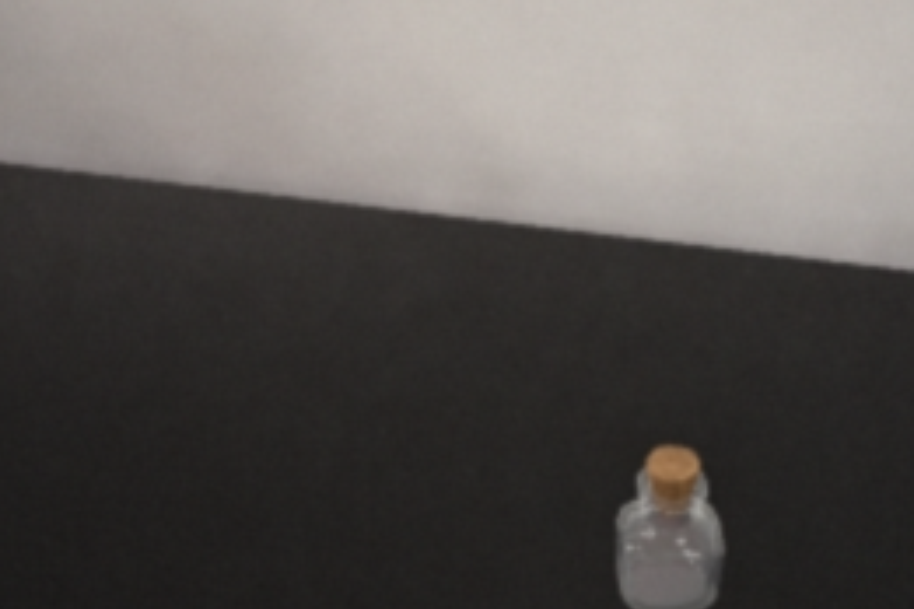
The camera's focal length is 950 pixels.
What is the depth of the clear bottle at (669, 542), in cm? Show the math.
Real size ≈ 1.6 cm
Endpoints: (617, 542), (721, 542)
Apparent size = 721 − 617 = 104 px
Distance from the camera = focal length × real size ÷ apparent size = 950 × 1.6 ÷ 104 = 14.6 cm
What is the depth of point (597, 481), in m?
0.18
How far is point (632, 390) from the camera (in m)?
0.20
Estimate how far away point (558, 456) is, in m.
0.19
